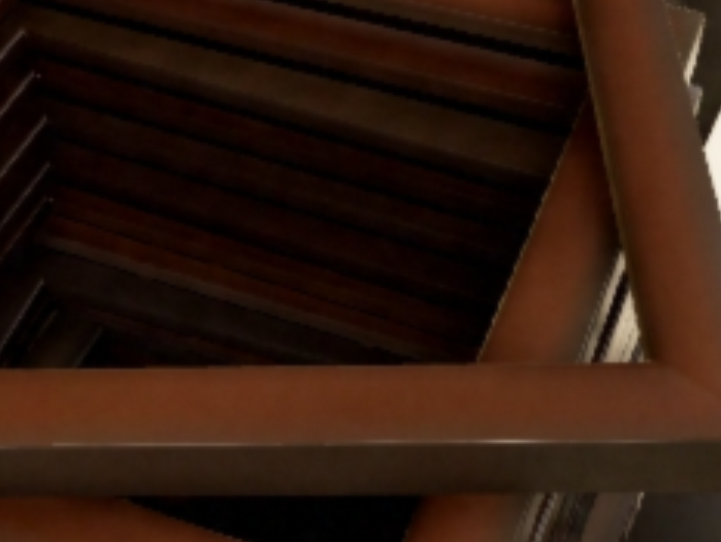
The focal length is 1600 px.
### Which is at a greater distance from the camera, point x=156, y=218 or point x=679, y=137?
point x=156, y=218

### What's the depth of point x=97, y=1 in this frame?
15.1 inches

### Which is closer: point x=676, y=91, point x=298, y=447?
point x=298, y=447

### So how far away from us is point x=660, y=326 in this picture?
10.8 inches

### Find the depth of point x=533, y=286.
11.8 inches

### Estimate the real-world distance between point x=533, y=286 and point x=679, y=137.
1.5 inches

